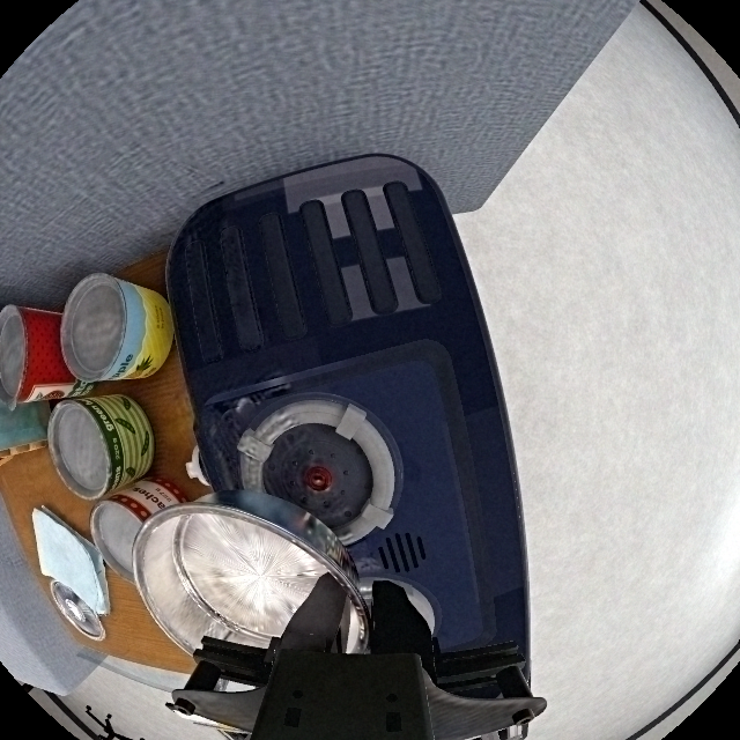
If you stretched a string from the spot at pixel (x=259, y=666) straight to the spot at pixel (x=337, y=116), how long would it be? 23.7 cm
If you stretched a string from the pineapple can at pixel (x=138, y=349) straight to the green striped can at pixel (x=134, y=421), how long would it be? 5.6 cm
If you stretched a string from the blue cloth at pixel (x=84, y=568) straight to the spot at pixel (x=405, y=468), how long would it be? 34.0 cm
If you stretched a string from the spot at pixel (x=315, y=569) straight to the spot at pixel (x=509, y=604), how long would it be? 14.7 cm
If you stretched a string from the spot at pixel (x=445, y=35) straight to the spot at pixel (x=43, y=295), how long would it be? 34.6 cm
